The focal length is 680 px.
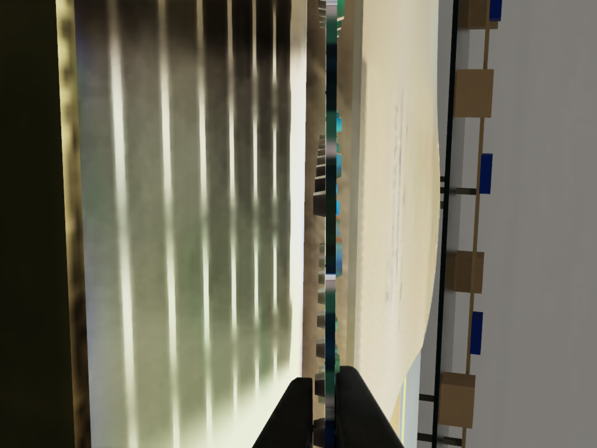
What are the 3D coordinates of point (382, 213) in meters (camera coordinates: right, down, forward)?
(0.035, -0.004, 0.286)

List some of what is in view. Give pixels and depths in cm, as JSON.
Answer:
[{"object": "circuit board panel", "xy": [321, 426], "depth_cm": 10.0}]

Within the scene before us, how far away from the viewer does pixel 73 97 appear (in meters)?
0.07

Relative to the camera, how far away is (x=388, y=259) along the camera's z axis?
310 millimetres

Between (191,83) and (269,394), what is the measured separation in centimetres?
10.8

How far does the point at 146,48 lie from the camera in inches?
5.01

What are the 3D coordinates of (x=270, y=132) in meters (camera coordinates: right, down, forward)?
(-0.008, -0.027, 0.200)

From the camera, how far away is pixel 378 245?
28.2 cm

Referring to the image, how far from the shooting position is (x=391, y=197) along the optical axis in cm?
30.7

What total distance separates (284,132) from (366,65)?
49 millimetres

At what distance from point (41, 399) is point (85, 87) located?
55 millimetres

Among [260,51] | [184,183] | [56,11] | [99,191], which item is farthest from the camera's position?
[260,51]

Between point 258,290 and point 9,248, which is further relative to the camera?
point 258,290

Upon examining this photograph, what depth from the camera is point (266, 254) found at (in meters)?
0.20

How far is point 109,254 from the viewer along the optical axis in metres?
0.12

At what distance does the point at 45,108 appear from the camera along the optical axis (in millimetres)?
68

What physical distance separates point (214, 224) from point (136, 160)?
0.132 feet

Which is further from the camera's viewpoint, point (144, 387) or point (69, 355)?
point (144, 387)
